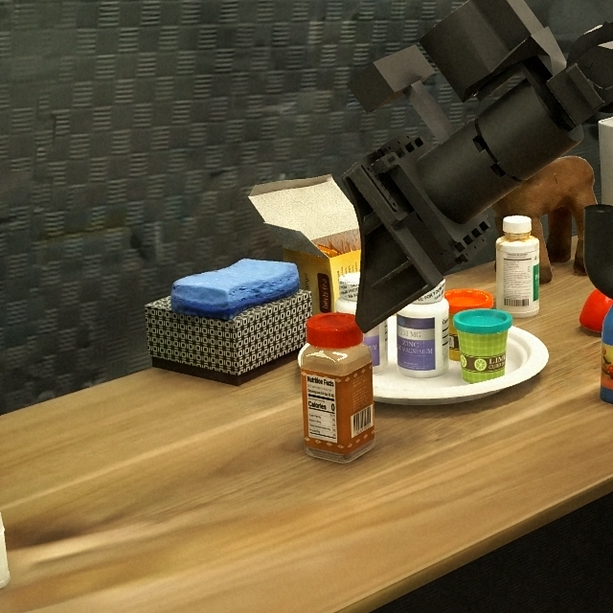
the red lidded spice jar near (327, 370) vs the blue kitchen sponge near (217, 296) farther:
the blue kitchen sponge
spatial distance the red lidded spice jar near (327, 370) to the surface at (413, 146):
17.9 cm
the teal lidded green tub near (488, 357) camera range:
127.4 cm
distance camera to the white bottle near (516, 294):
144.9 cm
